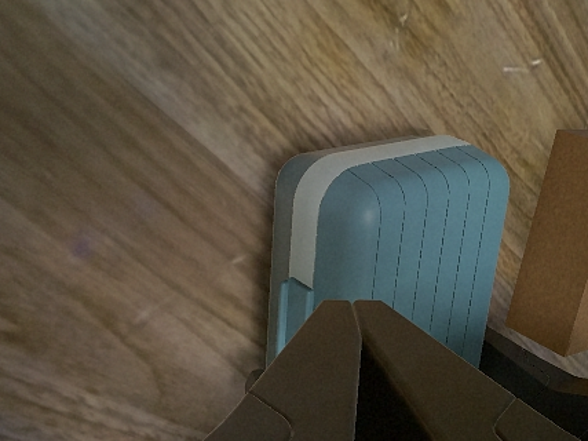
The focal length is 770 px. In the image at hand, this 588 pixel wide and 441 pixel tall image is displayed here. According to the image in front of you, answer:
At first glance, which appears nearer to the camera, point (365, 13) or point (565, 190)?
point (365, 13)

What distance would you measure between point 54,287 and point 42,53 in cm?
6.6

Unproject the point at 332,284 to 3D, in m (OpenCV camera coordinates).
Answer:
(0.012, 0.019, 0.231)

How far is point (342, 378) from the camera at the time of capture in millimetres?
79

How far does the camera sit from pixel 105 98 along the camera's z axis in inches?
8.19

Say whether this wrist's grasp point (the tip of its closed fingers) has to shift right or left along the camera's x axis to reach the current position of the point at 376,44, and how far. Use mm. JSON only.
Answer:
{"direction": "right", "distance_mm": 21}

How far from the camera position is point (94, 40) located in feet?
0.66

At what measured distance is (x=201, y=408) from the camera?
26.9cm

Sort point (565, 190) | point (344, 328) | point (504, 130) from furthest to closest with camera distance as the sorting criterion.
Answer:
point (565, 190)
point (504, 130)
point (344, 328)

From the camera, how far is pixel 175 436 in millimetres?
266

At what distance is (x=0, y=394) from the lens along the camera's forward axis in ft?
0.72

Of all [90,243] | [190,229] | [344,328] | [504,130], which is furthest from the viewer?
[504,130]

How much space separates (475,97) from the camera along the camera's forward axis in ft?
0.99

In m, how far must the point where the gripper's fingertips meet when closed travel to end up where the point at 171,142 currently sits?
0.13

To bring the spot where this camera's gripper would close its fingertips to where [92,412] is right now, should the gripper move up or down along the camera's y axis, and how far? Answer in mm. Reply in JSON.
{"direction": "down", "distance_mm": 44}

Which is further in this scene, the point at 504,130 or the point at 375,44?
the point at 504,130

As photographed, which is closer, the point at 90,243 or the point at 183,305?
the point at 90,243

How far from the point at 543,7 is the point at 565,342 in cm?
14.8

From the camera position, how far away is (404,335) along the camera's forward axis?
0.09 m

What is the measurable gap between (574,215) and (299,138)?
0.497 ft

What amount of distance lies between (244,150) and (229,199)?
0.64 inches

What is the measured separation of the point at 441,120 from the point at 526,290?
0.365ft

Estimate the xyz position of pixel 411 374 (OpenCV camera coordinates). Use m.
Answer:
(0.012, 0.016, 0.080)

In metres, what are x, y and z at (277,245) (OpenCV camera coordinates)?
(-0.005, 0.008, 0.253)

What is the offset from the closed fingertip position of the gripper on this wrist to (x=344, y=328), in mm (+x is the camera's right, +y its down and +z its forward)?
(-1, -3, -16)

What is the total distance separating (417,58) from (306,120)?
5.3cm

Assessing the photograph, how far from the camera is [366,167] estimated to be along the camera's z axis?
0.755ft
